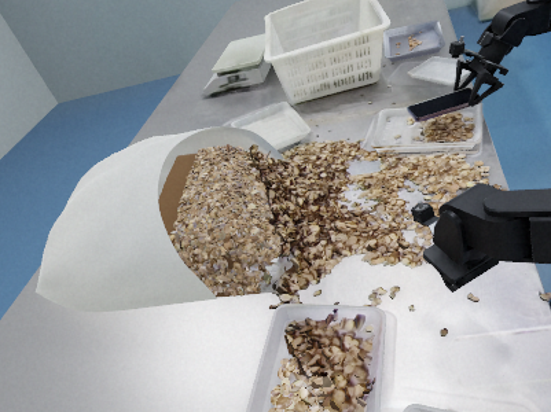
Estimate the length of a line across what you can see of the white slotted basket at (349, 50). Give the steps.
Real size ≈ 35.7 cm
Opposite edges: (268, 61), (383, 31)
Apparent size = sqrt((383 - 268)^2 + (61 - 31)^2) = 119 px
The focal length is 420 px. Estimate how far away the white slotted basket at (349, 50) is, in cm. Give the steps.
Distance = focal length * real size / apparent size = 420 * 35.7 / 119 = 126.0 cm
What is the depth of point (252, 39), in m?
1.793
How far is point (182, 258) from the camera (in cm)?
90.9
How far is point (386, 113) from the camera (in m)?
1.221
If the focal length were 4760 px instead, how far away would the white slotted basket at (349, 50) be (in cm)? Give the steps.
Distance = focal length * real size / apparent size = 4760 * 35.7 / 119 = 1428.0 cm
